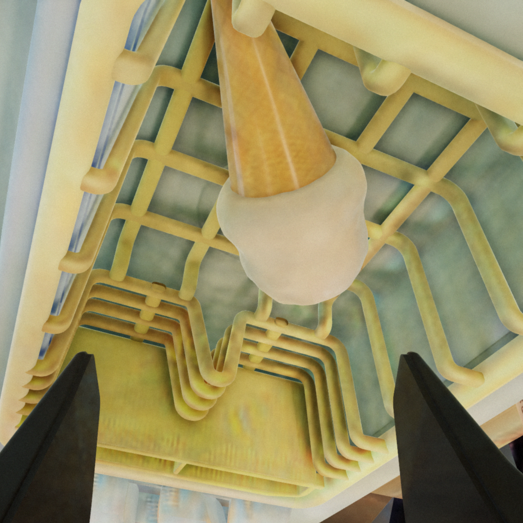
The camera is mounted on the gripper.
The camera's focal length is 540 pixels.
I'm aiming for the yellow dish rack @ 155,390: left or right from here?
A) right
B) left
B
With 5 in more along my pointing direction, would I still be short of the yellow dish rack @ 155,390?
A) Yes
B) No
B
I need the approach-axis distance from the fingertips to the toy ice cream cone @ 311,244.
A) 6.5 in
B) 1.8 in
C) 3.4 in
B
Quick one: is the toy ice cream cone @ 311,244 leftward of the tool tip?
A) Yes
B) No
B
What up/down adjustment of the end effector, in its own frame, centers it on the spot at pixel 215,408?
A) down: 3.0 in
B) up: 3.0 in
A
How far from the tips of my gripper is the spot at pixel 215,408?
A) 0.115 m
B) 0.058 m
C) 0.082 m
A
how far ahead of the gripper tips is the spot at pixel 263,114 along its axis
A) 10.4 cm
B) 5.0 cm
B
